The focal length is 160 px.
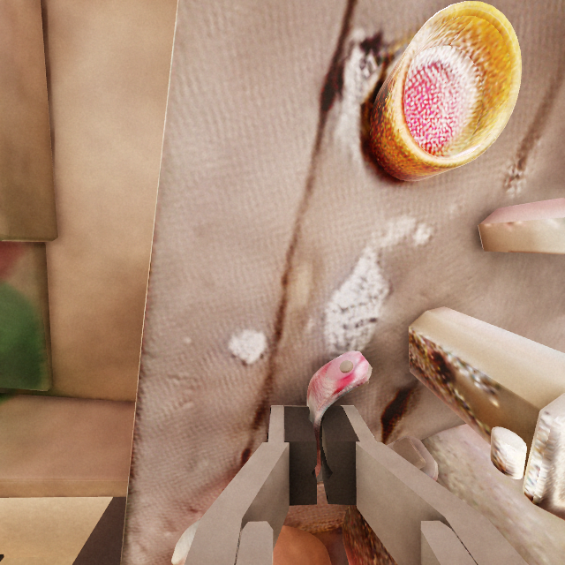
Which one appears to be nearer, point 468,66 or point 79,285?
point 468,66

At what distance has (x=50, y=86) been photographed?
4.56 inches

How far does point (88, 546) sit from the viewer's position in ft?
1.125

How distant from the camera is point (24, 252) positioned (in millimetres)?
128

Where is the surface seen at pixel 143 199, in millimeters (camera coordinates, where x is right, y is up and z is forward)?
(-117, 69, 137)

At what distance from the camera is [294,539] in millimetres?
86

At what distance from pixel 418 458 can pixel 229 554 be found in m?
0.072

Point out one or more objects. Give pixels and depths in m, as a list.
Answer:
- small yellow bottle cap [456, 92]: 0.047 m

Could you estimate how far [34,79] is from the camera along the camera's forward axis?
0.107 meters

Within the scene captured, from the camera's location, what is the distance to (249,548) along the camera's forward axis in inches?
1.06

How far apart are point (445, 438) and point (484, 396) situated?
65 mm

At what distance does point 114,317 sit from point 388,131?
23.1cm

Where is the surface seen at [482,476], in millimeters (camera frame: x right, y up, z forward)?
(83, -81, 68)

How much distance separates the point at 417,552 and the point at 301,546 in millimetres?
98

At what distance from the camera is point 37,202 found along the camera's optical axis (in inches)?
4.72

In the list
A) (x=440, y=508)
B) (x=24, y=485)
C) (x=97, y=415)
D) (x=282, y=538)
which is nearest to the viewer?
(x=440, y=508)

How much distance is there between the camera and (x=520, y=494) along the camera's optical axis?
0.062m

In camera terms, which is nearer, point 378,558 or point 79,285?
point 378,558
